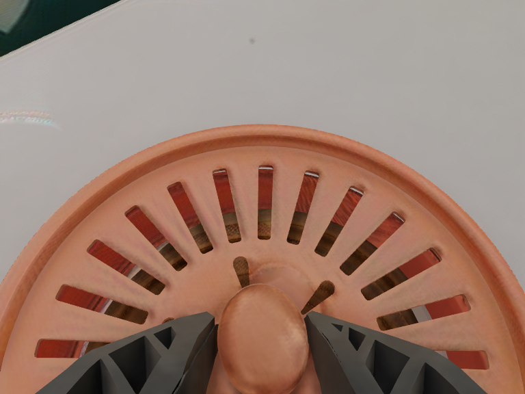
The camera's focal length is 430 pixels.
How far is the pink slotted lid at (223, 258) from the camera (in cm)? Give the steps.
True span ~ 15.2 cm
Edges: (16, 258), (504, 258)
Span in the image = 504 - 16 = 488 px
Distance from the camera = focal length * true span / span in the image = 430 * 15.2 / 488 = 13.4 cm
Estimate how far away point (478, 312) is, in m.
0.132
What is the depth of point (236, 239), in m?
0.170
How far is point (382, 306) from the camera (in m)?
0.133
